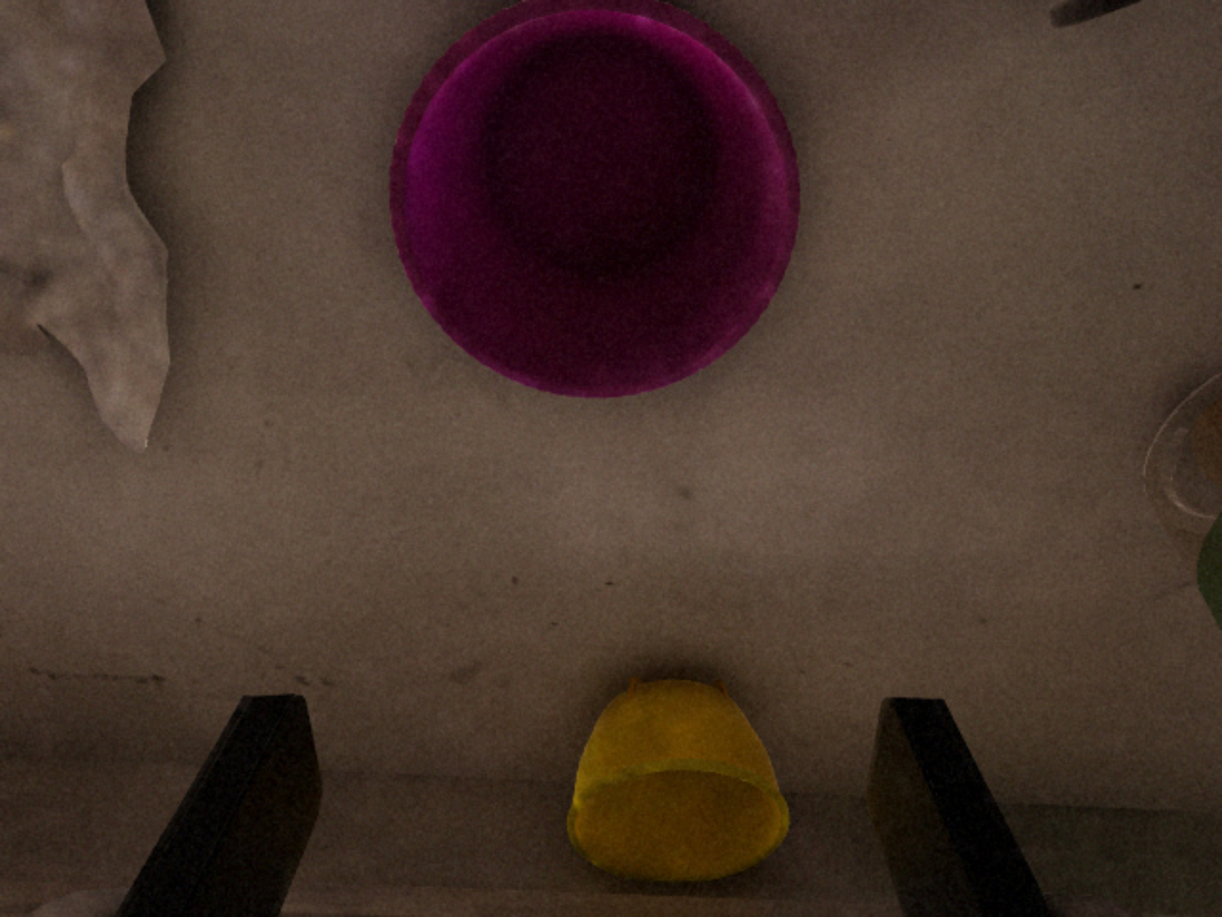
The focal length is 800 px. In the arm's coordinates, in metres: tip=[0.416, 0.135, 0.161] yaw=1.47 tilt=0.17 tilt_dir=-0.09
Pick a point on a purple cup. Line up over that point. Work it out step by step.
Purple cup: pixel (579, 251)
Going straight down, the gripper lands at: (598, 422)
Offset right in the picture ≈ -0.004 m
Offset up in the picture ≈ 0.042 m
Picture right, in the arm's axes = (cos(yaw), sin(yaw)) = (cos(1.47), sin(1.47)) = (0.101, 0.995)
Picture up, in the arm's axes = (-sin(yaw), cos(yaw)) = (-0.995, 0.101)
Move = offset right · picture right + offset up · picture up = -0.004 · (0.101, 0.995) + 0.042 · (-0.995, 0.101) = (-0.042, 0.000) m
New position = tip + move = (0.416, 0.135) + (-0.042, 0.000) = (0.374, 0.135) m
Distance to move = √((-0.042)² + 0.000²) = 0.042 m
Lined up before moving (within 0.02 m)? 0.042 ≥ 0.02, so no
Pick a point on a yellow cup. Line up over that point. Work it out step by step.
Yellow cup: pixel (688, 797)
Going straight down, the gripper lands at: (598, 422)
Offset right in the picture ≈ 0.026 m
Offset up in the picture ≈ -0.128 m
Picture right, in the arm's axes = (cos(yaw), sin(yaw)) = (cos(1.47), sin(1.47)) = (0.101, 0.995)
Picture up, in the arm's axes = (-sin(yaw), cos(yaw)) = (-0.995, 0.101)
Move = offset right · picture right + offset up · picture up = 0.026 · (0.101, 0.995) + (-0.128) · (-0.995, 0.101) = (0.130, 0.013) m
New position = tip + move = (0.416, 0.135) + (0.130, 0.013) = (0.546, 0.148) m
Distance to move = √(0.130² + 0.013²) = 0.131 m
Lined up before moving (within 0.02 m)? 0.131 ≥ 0.02, so no
